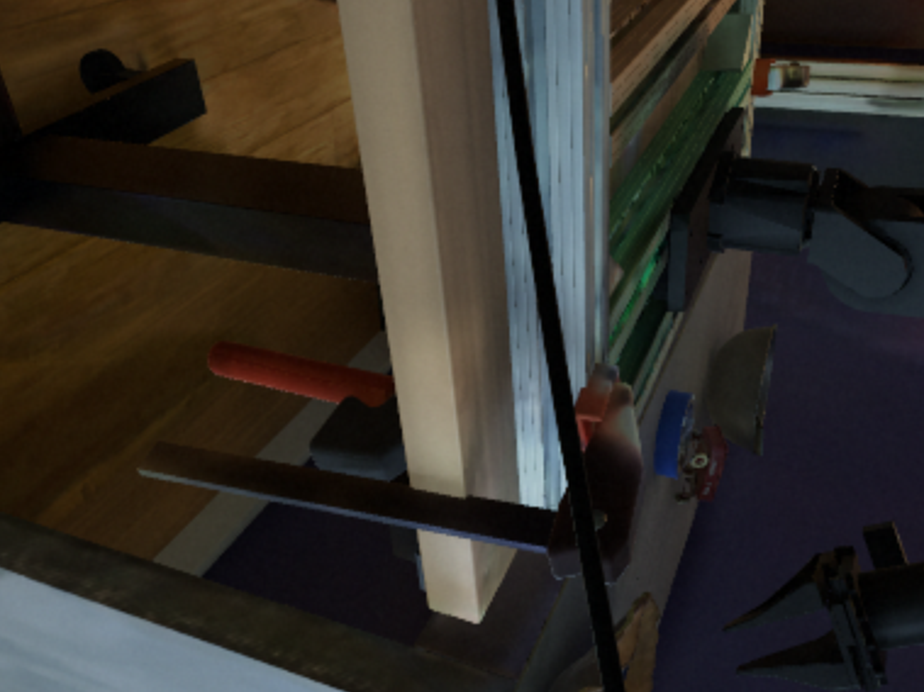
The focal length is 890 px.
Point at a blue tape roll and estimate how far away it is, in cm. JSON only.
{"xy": [676, 442], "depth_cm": 93.5}
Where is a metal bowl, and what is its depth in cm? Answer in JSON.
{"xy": [749, 381], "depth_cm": 122.7}
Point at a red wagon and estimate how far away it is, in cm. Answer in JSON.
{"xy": [705, 466], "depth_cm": 109.8}
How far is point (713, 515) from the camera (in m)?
1.414
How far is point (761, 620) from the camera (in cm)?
66.9
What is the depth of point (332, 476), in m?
0.418
